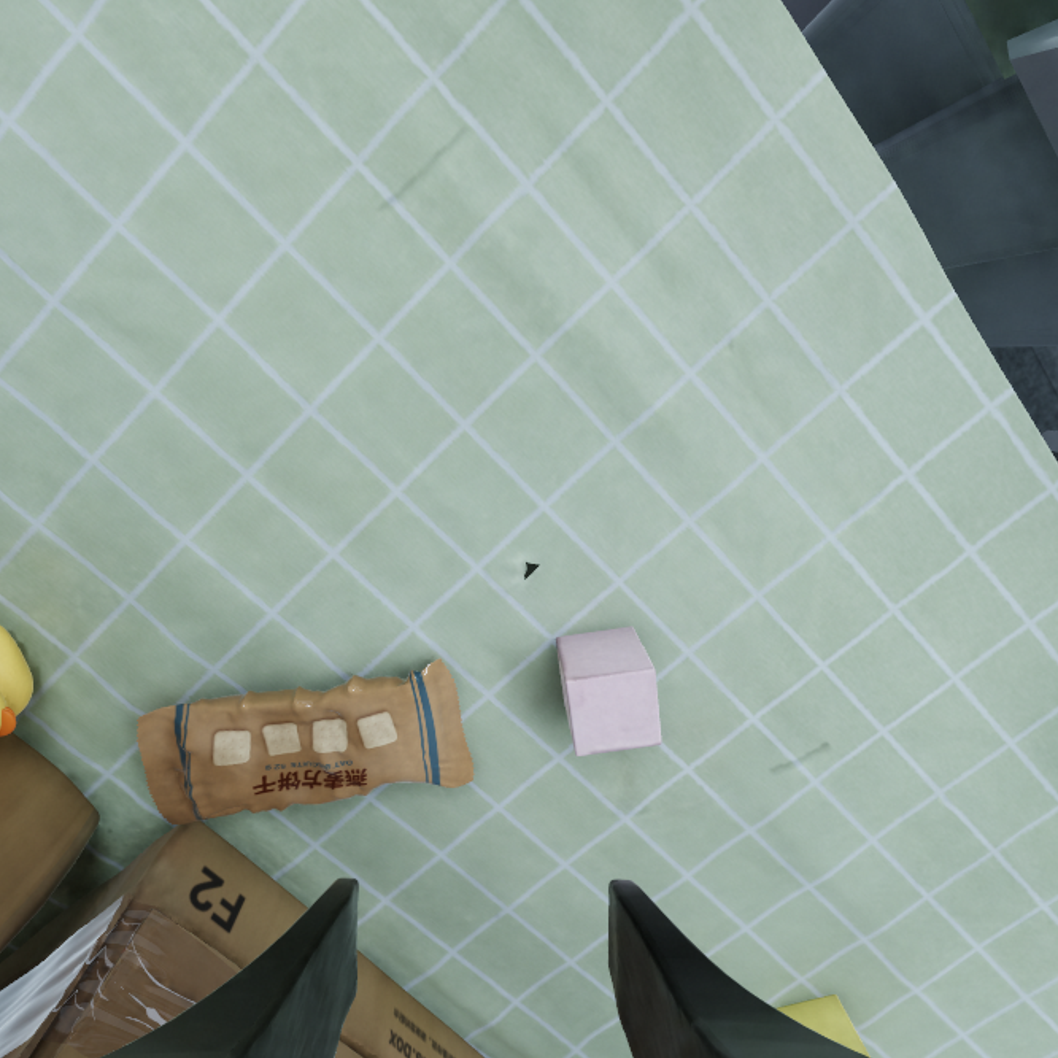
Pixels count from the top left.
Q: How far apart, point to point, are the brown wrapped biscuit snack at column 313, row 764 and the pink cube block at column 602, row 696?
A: roughly 0.131 m
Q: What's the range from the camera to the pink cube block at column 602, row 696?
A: roughly 0.207 m
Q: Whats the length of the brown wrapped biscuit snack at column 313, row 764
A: roughly 0.139 m
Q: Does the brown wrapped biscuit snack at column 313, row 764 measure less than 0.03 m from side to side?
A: no
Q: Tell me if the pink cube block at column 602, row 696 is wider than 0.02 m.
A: yes
